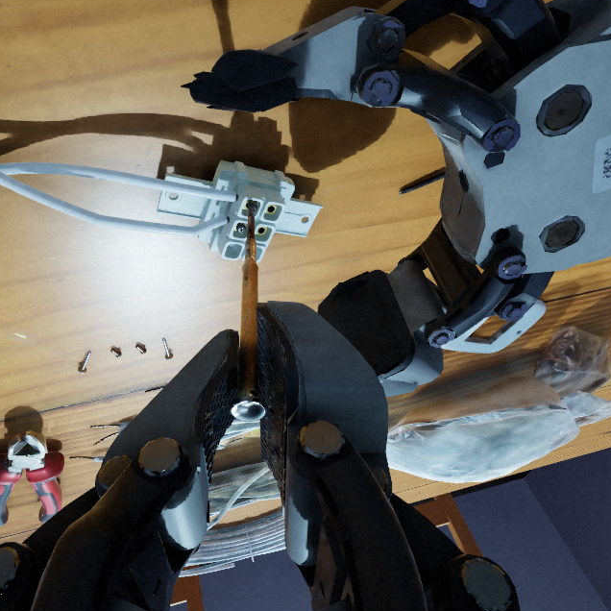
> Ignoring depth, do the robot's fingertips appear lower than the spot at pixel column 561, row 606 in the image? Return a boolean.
False
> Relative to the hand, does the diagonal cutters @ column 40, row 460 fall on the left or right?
left
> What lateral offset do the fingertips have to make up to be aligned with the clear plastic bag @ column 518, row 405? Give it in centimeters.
right: 21.1
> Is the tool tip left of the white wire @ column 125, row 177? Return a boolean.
False
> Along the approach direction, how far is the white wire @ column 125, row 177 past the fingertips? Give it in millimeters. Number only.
69
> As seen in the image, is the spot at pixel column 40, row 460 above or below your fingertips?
Below
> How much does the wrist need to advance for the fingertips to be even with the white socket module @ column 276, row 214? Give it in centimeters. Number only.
8.1
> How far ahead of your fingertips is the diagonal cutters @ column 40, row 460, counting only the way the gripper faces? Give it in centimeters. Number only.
7.2
